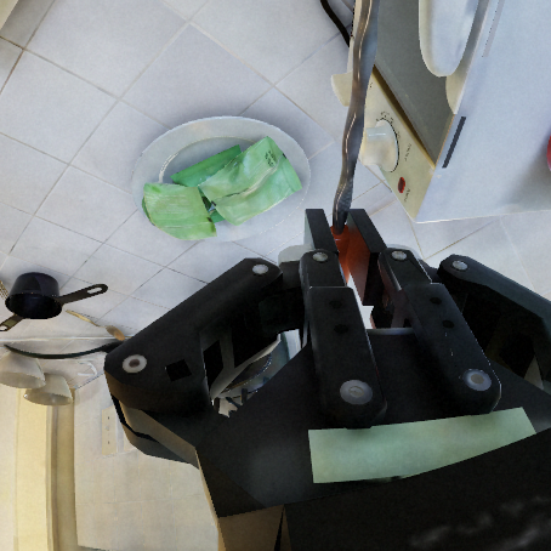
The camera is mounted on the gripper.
Does the camera see the point at [97, 233] at a greater distance than the green sachet near [171, 211]?
=> yep
How far into the scene is the point at [23, 146], counting from the camera? In cm, please.
=> about 40.1 centimetres
20 centimetres: is the point at [78, 145] farther than that from the camera?
=> yep
Give me the depth of the point at [232, 459]. In cm, please.
=> about 7.1 centimetres
depth of the point at [500, 503]
In cm, please.
=> about 3.8 centimetres
Could you estimate how far the point at [238, 463] is from the camera? In cm, please.
=> about 7.0 centimetres
What distance separates the point at [339, 450] from the camera? In cm, please.
=> about 6.8 centimetres
